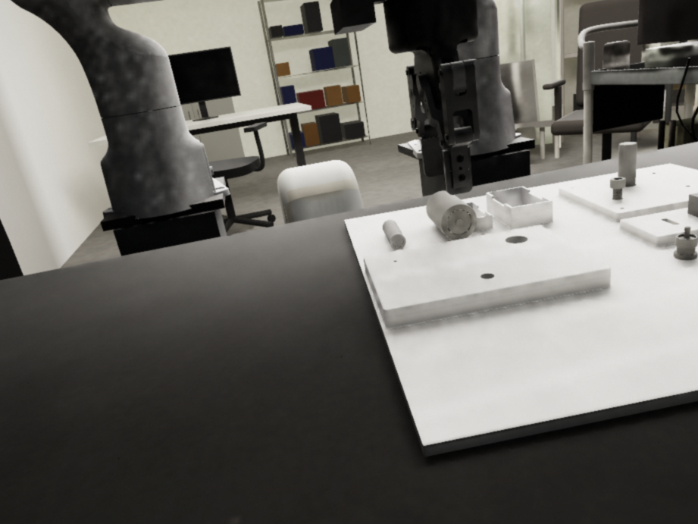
Q1. If I'm looking through this camera, how far away is the dark gray cylinder @ column 629, row 171 in inches? Return JSON.
A1. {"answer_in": 20.0}

Q2. How far is it from the thick gray cylinder @ column 462, row 216 over to the cart @ column 643, row 98 in inches? Return JSON.
A2. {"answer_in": 60.9}

Q3. closer to camera: the thick gray cylinder @ column 462, row 216 or the cart @ column 643, row 98? Return JSON.
A3. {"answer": "thick gray cylinder"}

Q4. Measure pixel column 123, row 139 to the small dark stepped cylinder @ column 687, row 250, straight line. (Unit: inches) Return JSON.
A4. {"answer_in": 26.6}

Q5. What's the camera depth reading for pixel column 216, row 292 in inches? Return JSON.
A5. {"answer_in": 18.1}

Q6. How much deeper does pixel column 643, row 94 sit in the image than pixel column 238, row 459 in inches? Return JSON.
A6. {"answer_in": 55.8}

Q7. Camera distance of pixel column 475, row 64 in inches? Return JSON.
A7. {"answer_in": 31.3}

Q8. Give an estimate of the distance between pixel column 518, row 522 and the dark gray cylinder @ column 629, row 171. (Unit: inches) Return JSON.
A8. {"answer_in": 16.6}

